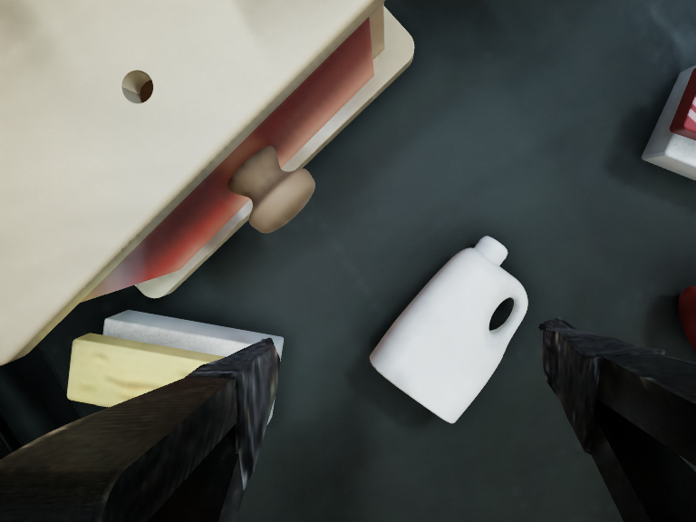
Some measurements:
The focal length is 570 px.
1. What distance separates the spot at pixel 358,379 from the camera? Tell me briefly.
Approximately 0.246m.
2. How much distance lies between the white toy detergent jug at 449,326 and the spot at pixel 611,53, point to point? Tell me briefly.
approx 0.126m
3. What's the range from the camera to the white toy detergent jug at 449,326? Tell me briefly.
It's roughly 0.215m from the lens.
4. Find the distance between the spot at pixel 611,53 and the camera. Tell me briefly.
The camera is 0.226m from the spot at pixel 611,53.
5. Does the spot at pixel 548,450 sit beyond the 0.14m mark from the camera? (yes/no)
yes
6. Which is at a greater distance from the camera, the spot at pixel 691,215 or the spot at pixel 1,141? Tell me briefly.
I'd go with the spot at pixel 691,215.
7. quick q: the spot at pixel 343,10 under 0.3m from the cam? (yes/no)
yes
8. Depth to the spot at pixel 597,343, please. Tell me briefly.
Approximately 0.120m.
